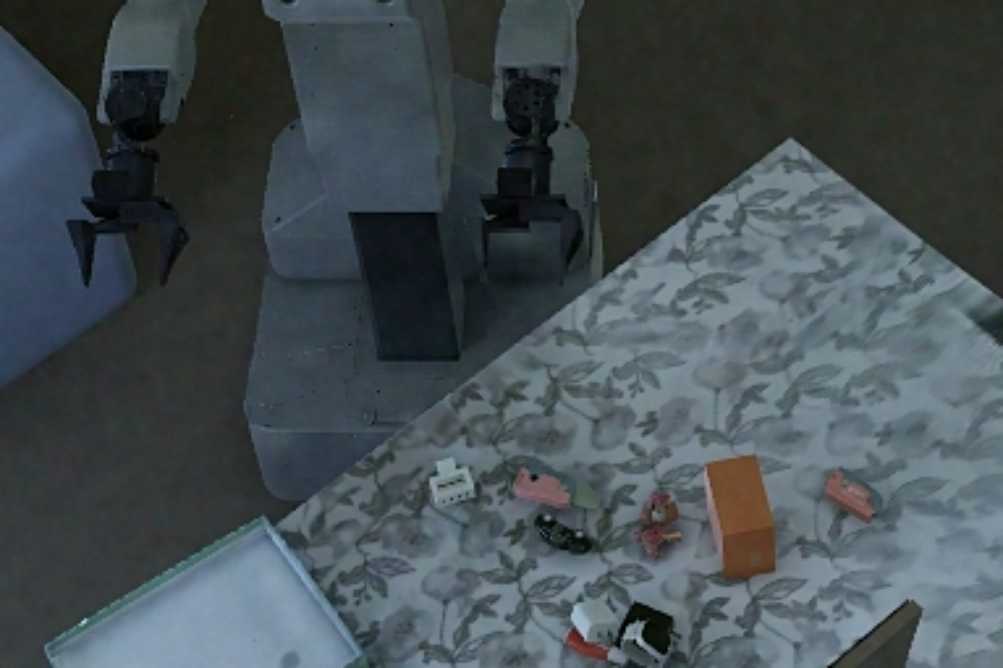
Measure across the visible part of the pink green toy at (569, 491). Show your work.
Real size ≈ 10.5 cm
Edges: (516, 477), (599, 500)
Apparent size = √((599 - 516)² + (500 - 477)²) = 86 px
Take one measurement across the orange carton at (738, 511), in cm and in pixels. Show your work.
Real size ≈ 14.1 cm
Edges: (726, 458), (754, 575)
Apparent size = √((754 - 726)² + (575 - 458)²) = 120 px
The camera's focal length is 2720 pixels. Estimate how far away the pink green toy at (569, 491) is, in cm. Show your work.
Distance from the camera = focal length · real size / apparent size = 2720 · 10.5 / 86 = 332.1 cm
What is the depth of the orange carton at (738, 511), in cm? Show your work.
Distance from the camera = focal length · real size / apparent size = 2720 · 14.1 / 120 = 319.6 cm
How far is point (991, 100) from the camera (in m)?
4.62
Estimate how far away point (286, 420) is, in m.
3.96
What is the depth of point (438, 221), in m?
3.80
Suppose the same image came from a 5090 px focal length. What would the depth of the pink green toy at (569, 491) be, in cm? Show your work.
Distance from the camera = focal length · real size / apparent size = 5090 · 10.5 / 86 = 621.5 cm
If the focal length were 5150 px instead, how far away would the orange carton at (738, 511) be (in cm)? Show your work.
Distance from the camera = focal length · real size / apparent size = 5150 · 14.1 / 120 = 605.1 cm
